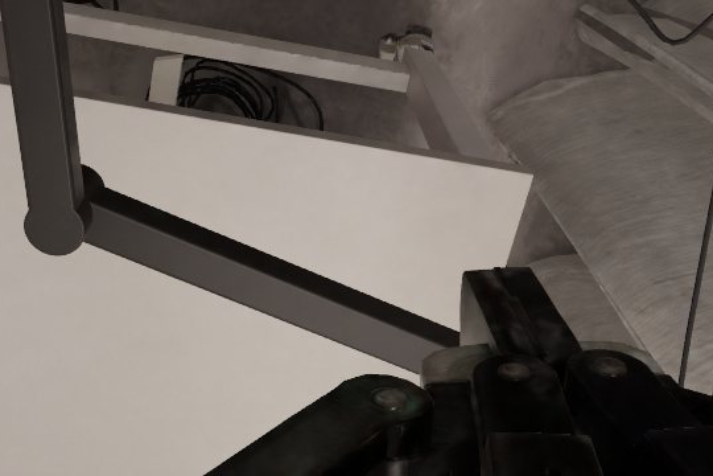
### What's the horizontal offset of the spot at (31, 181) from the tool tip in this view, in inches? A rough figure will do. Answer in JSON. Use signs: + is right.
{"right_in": -6}

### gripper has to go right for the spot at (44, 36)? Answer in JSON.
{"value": false}

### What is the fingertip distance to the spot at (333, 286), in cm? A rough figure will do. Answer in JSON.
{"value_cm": 28}

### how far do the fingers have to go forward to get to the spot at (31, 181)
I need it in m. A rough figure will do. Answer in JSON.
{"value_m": 0.22}

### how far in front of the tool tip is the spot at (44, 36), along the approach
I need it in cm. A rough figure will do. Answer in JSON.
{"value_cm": 22}

